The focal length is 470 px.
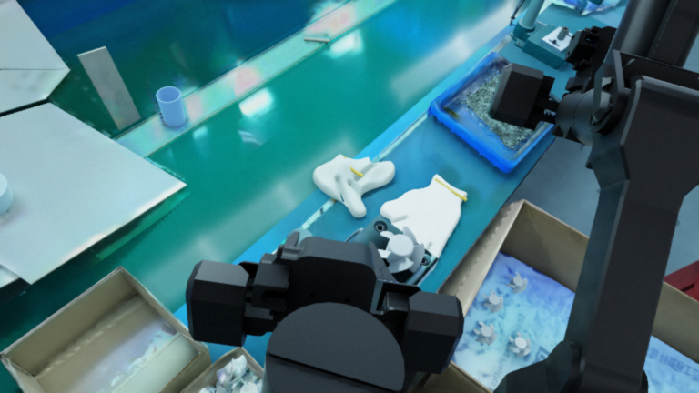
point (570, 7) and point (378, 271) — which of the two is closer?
point (378, 271)

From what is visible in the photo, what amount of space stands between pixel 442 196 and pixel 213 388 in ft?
1.81

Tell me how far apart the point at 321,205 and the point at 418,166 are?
236 mm

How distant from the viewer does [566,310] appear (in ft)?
3.28

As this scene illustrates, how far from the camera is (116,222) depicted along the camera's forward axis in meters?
0.78

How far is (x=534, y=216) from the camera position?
97.8cm

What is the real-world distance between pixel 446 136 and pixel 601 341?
80.3 centimetres

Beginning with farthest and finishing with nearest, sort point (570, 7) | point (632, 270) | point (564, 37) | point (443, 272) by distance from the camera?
point (570, 7) → point (564, 37) → point (443, 272) → point (632, 270)

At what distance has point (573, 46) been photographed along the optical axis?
452 millimetres

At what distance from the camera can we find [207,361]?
2.235 feet

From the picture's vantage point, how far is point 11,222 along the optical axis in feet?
2.41

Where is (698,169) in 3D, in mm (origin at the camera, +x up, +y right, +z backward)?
(18, 230, -307)

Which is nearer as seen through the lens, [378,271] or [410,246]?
[378,271]

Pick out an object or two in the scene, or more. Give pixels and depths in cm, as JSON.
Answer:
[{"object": "crumpled white glove", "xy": [343, 180], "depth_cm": 92.7}, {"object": "white plastic impeller", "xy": [410, 253], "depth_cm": 42.3}, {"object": "fan rotor", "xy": [228, 374], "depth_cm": 62.7}, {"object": "flat white sheets", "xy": [40, 165], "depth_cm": 82.8}]

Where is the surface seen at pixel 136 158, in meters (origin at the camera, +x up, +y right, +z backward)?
(0.072, -0.409, -0.892)

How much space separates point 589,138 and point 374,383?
0.32m

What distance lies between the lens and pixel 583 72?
457mm

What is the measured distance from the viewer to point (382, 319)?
0.32 m
